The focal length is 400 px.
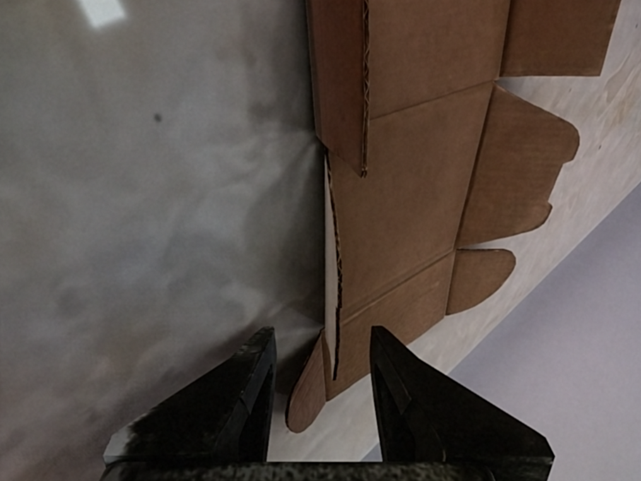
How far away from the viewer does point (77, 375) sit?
0.128 metres

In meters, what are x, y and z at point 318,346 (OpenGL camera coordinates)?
(-0.001, -0.053, -0.200)

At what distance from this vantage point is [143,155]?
11.0cm

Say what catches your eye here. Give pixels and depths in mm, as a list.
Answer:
- brown cardboard box (448, 147): 189 mm

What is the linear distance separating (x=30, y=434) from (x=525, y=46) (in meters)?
0.239

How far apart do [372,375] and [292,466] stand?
0.258ft

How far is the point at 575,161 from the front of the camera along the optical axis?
0.315 m

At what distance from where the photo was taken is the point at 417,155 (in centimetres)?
17.7

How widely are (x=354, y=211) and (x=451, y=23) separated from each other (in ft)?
0.265

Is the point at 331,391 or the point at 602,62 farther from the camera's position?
the point at 331,391

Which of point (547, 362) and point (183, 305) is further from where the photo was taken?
point (547, 362)

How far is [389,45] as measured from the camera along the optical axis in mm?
140

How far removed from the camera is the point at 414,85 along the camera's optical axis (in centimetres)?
15.5

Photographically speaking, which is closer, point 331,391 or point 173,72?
point 173,72

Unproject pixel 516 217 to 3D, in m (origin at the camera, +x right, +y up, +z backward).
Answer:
(0.111, 0.013, -0.227)

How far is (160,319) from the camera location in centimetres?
13.8

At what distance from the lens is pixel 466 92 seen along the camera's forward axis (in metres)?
0.177

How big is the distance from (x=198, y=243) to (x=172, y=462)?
2.92 inches
